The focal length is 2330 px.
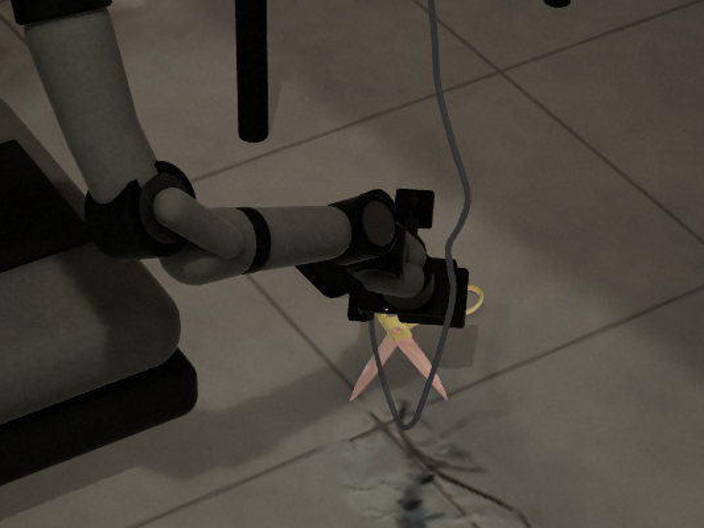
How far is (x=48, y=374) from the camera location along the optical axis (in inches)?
90.02

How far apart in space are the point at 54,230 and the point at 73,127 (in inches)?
13.83

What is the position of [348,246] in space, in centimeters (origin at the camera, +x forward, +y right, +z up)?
(229.9, -0.4, 1.8)

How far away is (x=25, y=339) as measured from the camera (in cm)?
228.6

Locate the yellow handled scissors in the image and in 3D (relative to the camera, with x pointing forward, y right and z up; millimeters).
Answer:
(391, 326), at (2594, 44, -70)

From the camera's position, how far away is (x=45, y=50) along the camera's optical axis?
205.3 cm

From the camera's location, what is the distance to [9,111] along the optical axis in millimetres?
2604

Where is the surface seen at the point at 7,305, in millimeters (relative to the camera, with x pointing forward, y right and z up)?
(2325, -343, -41)

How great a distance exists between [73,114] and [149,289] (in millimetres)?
327

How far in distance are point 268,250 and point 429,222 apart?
0.33 metres

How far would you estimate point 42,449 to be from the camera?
2.33 m

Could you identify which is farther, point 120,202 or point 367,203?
point 367,203

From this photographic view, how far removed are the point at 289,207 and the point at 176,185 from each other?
171 mm

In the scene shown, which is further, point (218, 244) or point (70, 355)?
point (70, 355)

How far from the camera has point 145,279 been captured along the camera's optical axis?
2.37 m

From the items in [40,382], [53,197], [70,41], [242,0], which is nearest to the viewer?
[70,41]

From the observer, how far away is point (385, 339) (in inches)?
101.69

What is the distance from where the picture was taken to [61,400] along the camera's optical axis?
7.614 feet
